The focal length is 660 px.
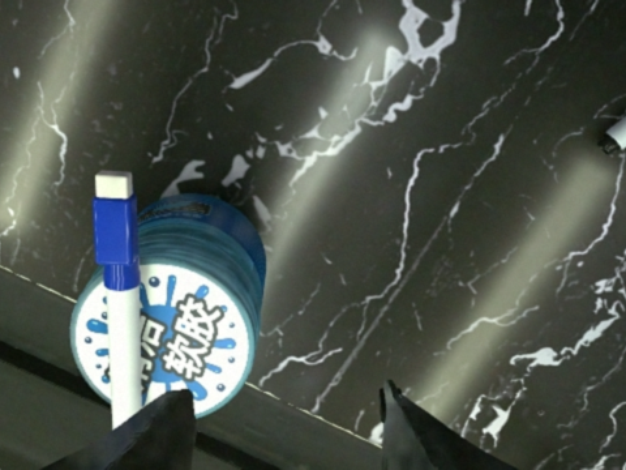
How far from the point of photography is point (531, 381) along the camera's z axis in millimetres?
307

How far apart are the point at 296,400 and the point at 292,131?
128 mm

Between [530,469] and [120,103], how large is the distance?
0.840 feet

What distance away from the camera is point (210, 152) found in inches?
10.55

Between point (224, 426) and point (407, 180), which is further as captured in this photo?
point (224, 426)

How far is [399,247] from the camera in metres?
0.283

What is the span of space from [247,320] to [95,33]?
0.420ft

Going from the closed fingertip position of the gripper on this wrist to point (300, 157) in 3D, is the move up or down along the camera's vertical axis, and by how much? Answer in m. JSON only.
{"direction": "up", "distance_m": 0.059}

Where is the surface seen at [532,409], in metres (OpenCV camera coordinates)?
(0.103, 0.082, 0.312)

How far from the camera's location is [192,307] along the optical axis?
0.695 feet

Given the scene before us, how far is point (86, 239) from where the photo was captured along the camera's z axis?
0.922ft

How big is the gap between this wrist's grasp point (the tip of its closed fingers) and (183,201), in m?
0.146

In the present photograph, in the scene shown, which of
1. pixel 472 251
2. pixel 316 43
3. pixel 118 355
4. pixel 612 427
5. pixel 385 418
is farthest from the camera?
pixel 612 427

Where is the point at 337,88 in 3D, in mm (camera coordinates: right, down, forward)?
(9, -58, 259)

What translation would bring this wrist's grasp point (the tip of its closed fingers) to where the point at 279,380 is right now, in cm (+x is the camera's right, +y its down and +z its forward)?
(-1.1, 4.1, 17.9)

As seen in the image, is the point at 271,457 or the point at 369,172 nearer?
the point at 369,172

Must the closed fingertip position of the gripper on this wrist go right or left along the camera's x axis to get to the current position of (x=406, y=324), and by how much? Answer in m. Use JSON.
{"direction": "right", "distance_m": 0.047}

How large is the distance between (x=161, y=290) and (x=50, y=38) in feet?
0.379

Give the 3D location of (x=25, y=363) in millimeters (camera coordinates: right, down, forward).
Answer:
(-134, 60, 303)

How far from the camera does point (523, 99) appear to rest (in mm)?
261

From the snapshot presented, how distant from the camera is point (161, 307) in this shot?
0.694 feet

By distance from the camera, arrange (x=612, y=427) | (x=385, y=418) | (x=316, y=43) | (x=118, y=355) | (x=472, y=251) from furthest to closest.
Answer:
(x=612, y=427) → (x=472, y=251) → (x=316, y=43) → (x=118, y=355) → (x=385, y=418)

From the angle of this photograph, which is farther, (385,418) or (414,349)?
(414,349)

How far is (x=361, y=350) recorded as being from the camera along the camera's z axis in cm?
30.1

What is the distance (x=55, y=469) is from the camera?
0.080 metres

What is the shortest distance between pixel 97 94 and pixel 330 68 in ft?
0.306
